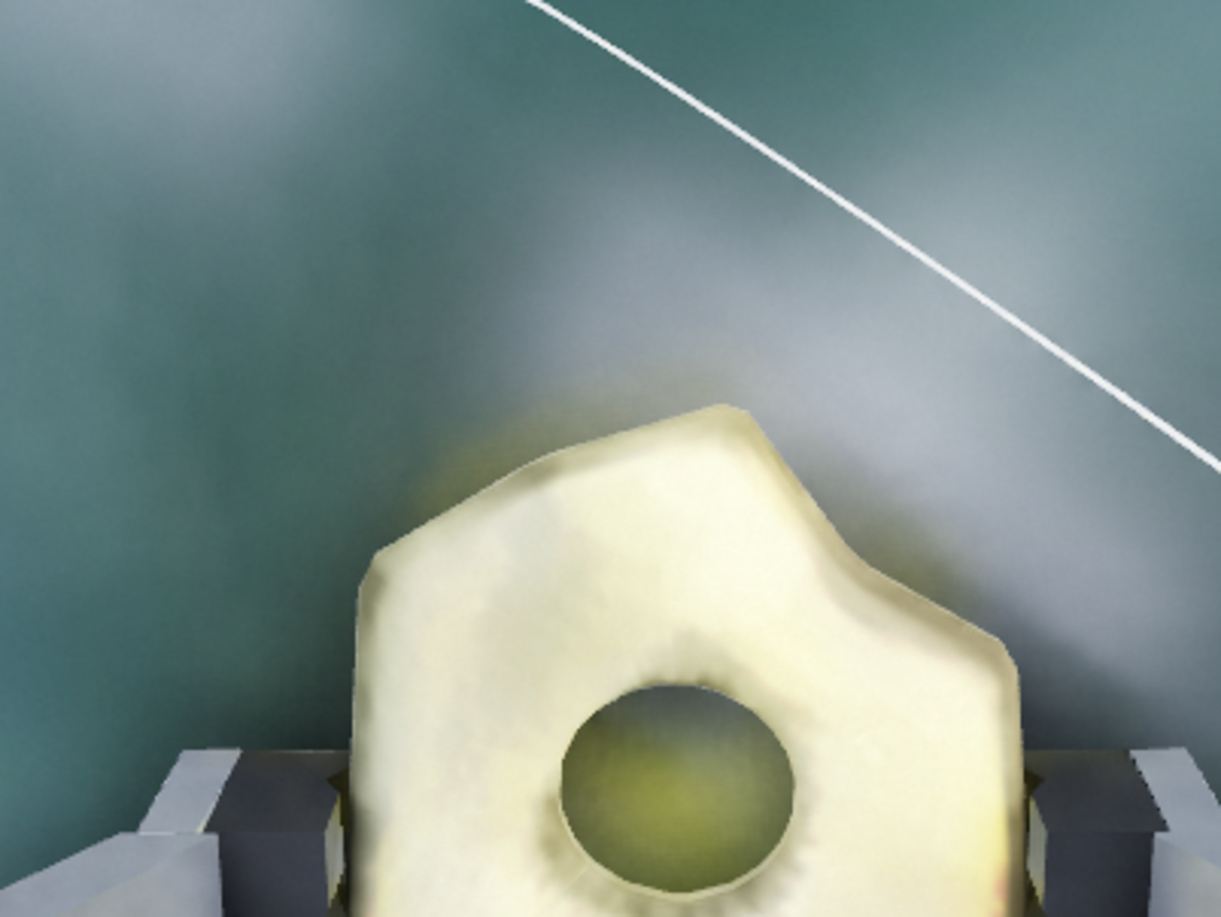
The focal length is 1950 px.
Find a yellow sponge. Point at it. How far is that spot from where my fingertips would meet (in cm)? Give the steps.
Where the fingertips would meet: pixel (685, 818), depth ≈ 16.9 cm
Yellow sponge: pixel (581, 620), depth ≈ 15.6 cm
Ahead = object depth - fingertip depth = 15.6 - 16.9 = -1.3 cm
Right of the fingertips ≈ -0.8 cm
Down from the fingertips ≈ -1.9 cm
Distance = √(ahead² + right² + down²) = √((-1.3)² + (-0.8)² + (-1.9)²) = 2.4 cm
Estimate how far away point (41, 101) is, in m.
0.175
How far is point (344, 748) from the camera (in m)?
0.179
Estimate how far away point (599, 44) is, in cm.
17.4
